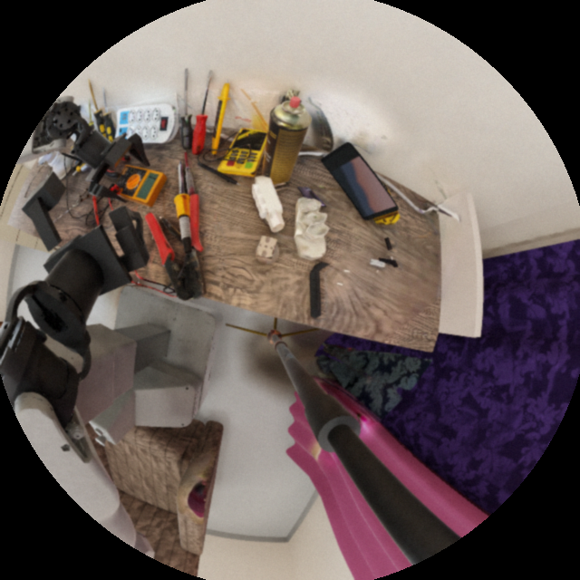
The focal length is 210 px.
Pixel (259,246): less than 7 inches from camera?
no
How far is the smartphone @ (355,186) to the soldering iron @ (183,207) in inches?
12.8
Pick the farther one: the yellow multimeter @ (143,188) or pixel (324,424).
yellow multimeter @ (143,188)
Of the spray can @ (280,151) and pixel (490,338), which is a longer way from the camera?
pixel (490,338)
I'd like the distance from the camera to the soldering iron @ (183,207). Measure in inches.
12.0
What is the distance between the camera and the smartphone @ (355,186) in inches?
14.3
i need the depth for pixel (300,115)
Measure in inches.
7.9
